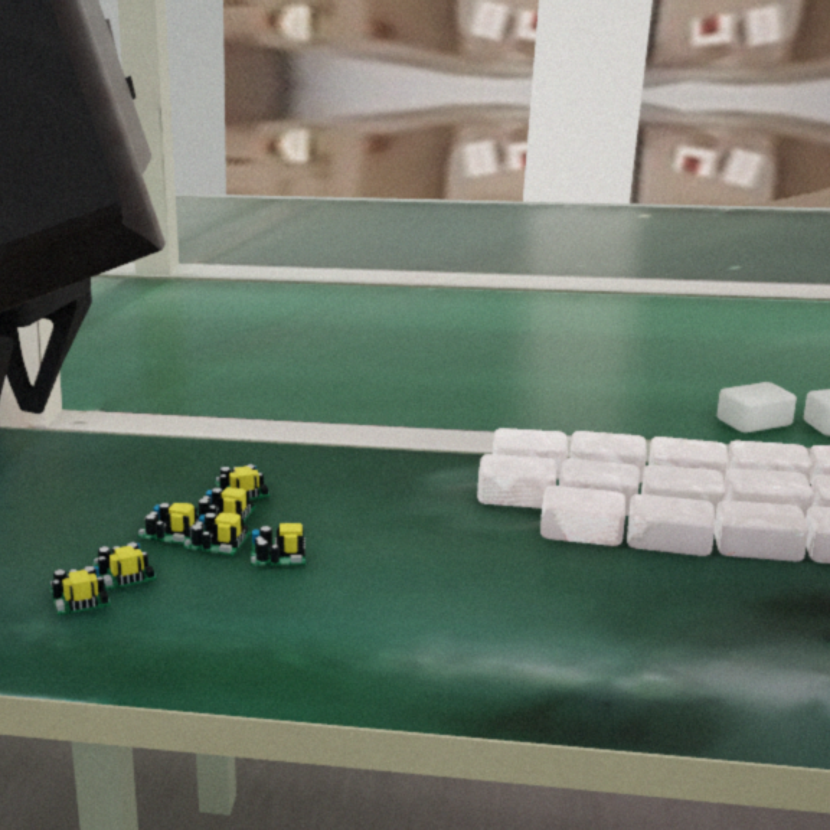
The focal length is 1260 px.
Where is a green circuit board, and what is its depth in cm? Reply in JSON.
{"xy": [65, 600], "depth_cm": 76.8}
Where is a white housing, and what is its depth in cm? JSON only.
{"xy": [659, 518], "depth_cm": 80.9}
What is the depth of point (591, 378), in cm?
110.3
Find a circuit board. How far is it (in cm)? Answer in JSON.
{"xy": [221, 532], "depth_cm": 82.1}
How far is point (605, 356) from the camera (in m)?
1.151
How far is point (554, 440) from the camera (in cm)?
92.2
